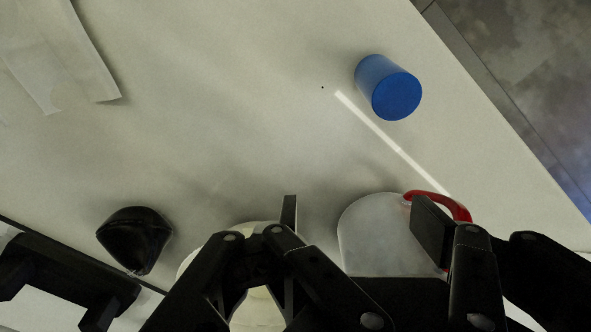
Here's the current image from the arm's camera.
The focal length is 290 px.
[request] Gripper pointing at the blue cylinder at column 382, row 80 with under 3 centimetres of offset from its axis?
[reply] No
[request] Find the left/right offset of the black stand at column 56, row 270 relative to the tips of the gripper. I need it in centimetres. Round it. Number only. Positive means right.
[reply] -29
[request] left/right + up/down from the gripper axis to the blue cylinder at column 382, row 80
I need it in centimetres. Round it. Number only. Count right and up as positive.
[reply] (2, 7)
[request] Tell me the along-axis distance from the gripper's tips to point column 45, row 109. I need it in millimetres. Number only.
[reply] 80
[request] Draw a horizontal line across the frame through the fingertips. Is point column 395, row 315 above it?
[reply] No
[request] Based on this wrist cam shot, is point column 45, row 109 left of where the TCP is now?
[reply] Yes
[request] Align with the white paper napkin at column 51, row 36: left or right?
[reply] left
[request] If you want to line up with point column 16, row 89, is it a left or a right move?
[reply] left
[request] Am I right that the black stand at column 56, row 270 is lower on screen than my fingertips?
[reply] Yes
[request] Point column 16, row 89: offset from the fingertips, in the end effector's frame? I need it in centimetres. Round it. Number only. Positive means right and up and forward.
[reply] (-25, 6, 8)
